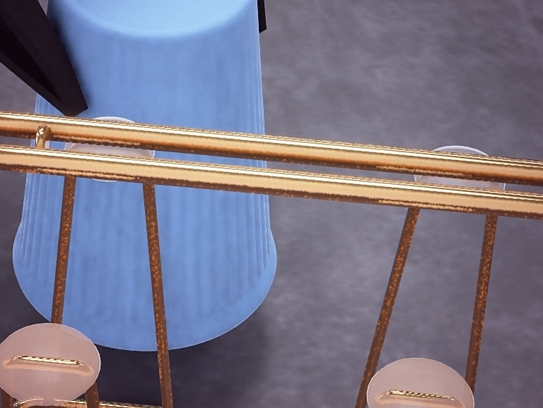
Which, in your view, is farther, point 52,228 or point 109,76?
point 52,228

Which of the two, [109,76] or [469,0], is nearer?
[109,76]

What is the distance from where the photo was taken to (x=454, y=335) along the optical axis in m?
0.605

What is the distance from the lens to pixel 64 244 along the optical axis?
46.9cm

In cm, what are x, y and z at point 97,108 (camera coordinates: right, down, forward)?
(-4.6, -2.5, 51.1)

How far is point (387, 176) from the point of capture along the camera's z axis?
658mm

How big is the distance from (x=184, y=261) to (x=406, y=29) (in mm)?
211

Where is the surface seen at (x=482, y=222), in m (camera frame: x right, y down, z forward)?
(0.071, 0.006, 0.644)

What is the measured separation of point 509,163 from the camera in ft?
1.328

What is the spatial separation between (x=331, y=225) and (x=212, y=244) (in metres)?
0.104

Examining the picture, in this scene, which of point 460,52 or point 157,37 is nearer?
point 157,37

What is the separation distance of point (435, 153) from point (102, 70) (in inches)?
5.02

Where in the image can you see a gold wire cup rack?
(106, 149)

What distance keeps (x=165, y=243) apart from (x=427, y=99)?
0.605ft

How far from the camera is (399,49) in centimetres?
71.1

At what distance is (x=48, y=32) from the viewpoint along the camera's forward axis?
0.503 metres

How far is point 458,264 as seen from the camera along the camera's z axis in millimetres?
629

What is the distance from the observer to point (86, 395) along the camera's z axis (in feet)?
1.324
